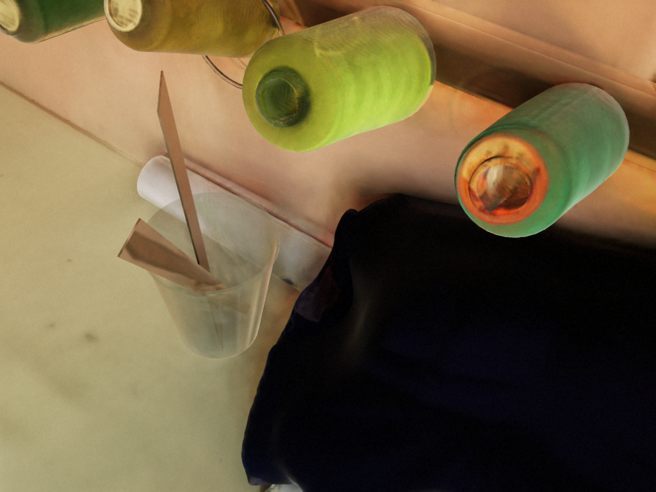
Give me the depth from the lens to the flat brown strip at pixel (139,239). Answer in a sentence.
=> Its depth is about 14.5 inches.
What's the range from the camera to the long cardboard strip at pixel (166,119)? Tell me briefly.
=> Approximately 17.3 inches.
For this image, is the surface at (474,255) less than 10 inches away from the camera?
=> no
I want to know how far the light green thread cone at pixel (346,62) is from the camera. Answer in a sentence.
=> That's 11.5 inches.
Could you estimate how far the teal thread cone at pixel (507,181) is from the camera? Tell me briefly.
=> About 10.7 inches from the camera.
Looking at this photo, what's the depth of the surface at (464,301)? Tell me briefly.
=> Approximately 13.8 inches.
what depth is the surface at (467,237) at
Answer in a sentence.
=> It's about 16.0 inches away.
